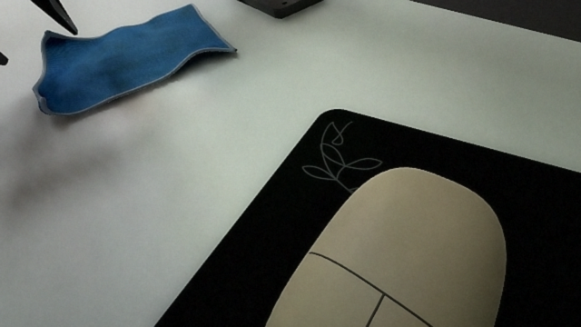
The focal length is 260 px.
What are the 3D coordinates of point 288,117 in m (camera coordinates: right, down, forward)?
(-0.002, -0.031, 0.179)

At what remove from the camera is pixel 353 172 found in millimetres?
138

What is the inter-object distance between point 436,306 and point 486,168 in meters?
0.089

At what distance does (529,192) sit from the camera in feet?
0.386

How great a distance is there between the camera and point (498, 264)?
7.8 cm

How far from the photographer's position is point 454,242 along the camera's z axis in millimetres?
78

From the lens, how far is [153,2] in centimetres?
38.8

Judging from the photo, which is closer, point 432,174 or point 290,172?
point 432,174

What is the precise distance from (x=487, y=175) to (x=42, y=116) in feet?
1.076

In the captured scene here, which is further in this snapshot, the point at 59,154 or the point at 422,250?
the point at 59,154

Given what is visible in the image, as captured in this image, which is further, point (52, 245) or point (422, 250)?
point (52, 245)

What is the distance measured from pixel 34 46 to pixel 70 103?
0.204m

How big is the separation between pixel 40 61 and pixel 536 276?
1.528 ft

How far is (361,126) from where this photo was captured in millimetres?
159

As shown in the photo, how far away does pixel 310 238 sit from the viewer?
0.119 m

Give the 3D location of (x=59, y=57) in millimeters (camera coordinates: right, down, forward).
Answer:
(-247, -113, 281)

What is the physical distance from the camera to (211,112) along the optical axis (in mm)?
196

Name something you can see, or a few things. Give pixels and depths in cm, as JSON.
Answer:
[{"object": "blue cloth", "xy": [91, 80], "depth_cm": 25.0}]
